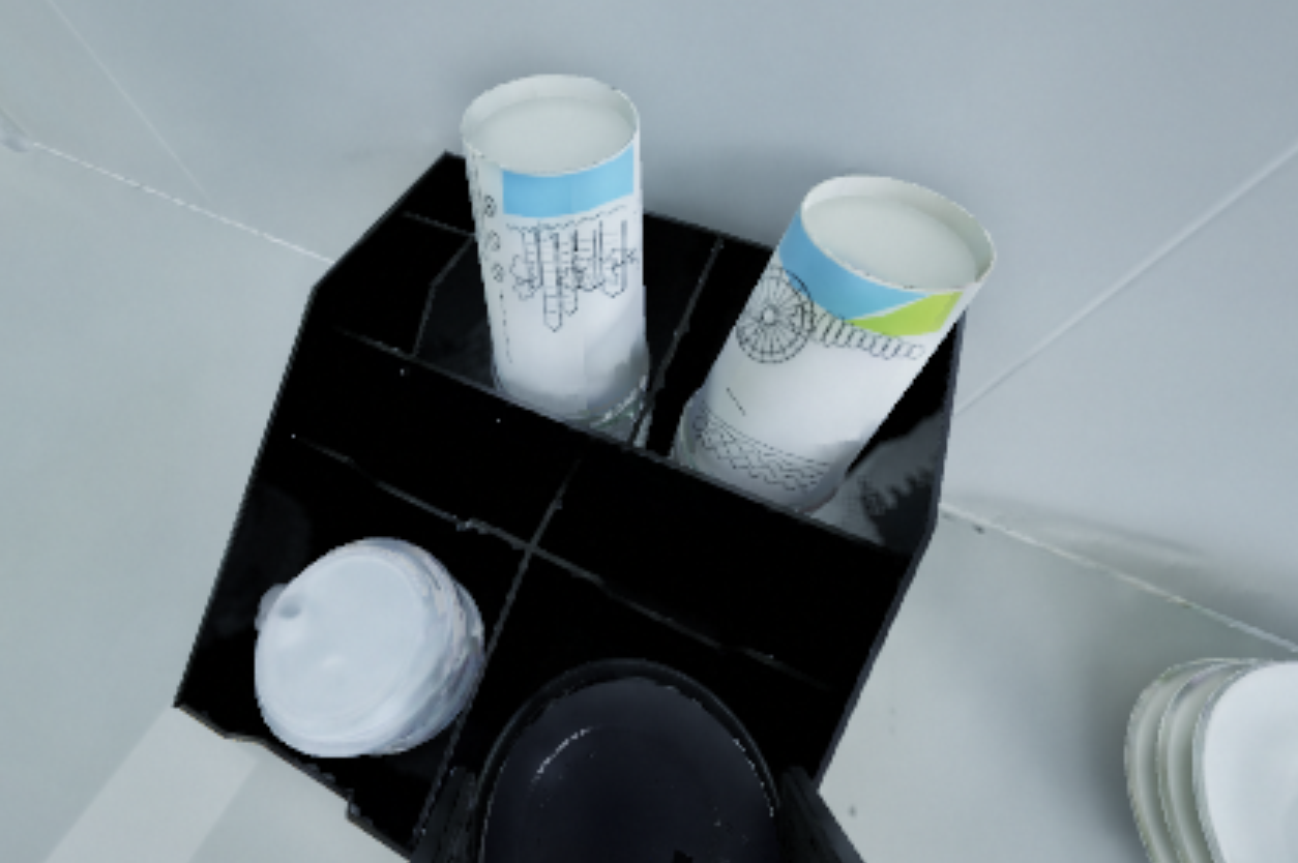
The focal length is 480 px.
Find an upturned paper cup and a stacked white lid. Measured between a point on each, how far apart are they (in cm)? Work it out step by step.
Upturned paper cup: pixel (563, 358), depth ~ 20.4 cm
Stacked white lid: pixel (327, 625), depth ~ 21.1 cm
Offset in the image plane ~ 15.6 cm
Depth offset = 21.1 - 20.4 = 0.7 cm
Total distance = sqrt(offset in the image plane**2 + depth offset**2) = sqrt(15.6**2 + 0.7**2) = 15.6 cm
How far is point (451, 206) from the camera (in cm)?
26.5
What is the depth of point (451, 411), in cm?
24.1
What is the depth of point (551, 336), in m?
0.194
